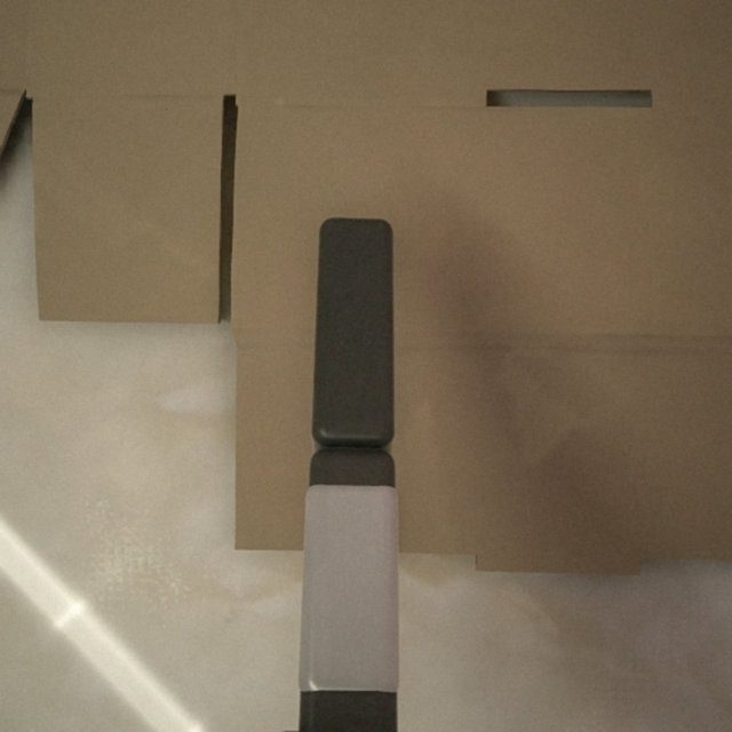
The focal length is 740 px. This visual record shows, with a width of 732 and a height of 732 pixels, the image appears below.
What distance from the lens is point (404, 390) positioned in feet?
0.550

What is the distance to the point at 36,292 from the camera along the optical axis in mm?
178

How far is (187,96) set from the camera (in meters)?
0.171

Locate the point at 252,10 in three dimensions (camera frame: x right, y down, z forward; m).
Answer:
(-0.026, -0.081, 0.170)

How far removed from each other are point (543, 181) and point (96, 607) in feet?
0.464

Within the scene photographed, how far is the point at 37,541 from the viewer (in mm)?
174

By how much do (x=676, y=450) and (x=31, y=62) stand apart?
17.3 cm

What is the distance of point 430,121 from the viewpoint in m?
0.168

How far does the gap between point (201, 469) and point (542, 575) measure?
0.272 ft

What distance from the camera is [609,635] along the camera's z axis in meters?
0.170

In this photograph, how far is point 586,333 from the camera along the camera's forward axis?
0.544 feet

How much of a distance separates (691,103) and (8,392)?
6.72 inches

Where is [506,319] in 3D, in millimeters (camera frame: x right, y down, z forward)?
(31, -10, 166)

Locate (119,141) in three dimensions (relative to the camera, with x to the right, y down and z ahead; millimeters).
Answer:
(-57, -52, 172)

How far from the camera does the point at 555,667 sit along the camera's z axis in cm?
17.0

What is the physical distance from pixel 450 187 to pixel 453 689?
0.374ft

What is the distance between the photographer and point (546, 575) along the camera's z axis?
0.171 metres

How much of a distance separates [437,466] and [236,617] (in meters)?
0.058
